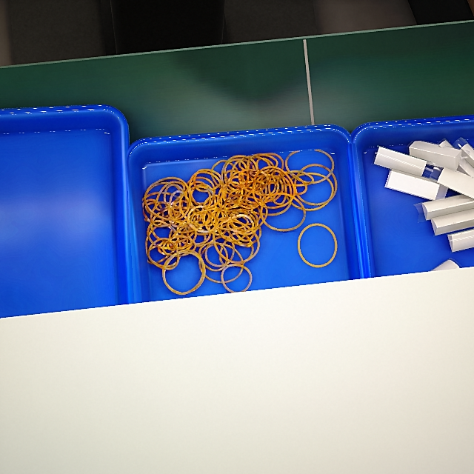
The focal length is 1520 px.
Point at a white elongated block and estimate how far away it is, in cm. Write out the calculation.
Location: (442, 177)
Edges: (450, 189), (458, 172)
Size in the image = sqrt((458 - 450)^2 + (189 - 172)^2) = 19 px
True size: about 2.1 cm
Depth = focal length * true size / size in the image = 1520 * 2.1 / 19 = 168.0 cm
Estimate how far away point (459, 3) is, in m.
2.23
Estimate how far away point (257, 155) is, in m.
1.64
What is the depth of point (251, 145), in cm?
163.5
